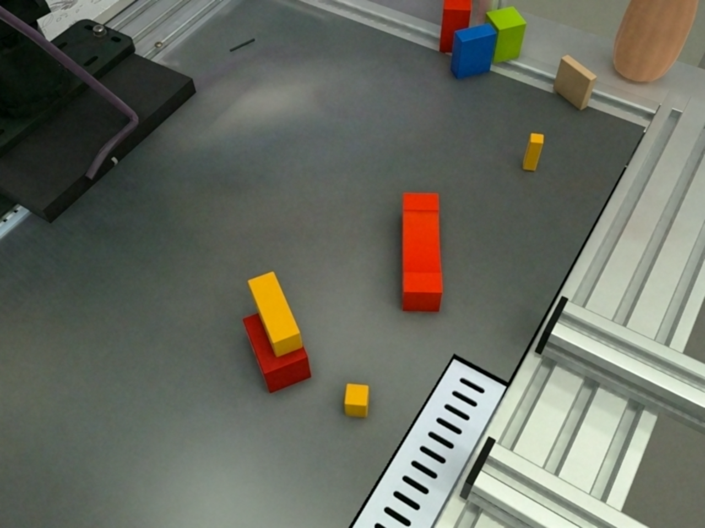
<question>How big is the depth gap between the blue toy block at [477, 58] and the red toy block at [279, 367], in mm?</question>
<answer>181 mm</answer>
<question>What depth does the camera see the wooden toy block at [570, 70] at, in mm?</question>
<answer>562 mm</answer>
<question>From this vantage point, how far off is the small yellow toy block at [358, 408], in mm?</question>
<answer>408 mm</answer>
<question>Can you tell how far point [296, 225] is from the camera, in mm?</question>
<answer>510 mm</answer>
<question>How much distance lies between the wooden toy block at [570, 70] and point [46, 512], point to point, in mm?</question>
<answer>518 mm</answer>
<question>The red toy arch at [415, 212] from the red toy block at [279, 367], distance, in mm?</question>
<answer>158 mm</answer>
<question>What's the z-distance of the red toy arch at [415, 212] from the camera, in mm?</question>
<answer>483 mm</answer>
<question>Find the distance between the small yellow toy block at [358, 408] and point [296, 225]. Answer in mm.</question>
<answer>166 mm</answer>
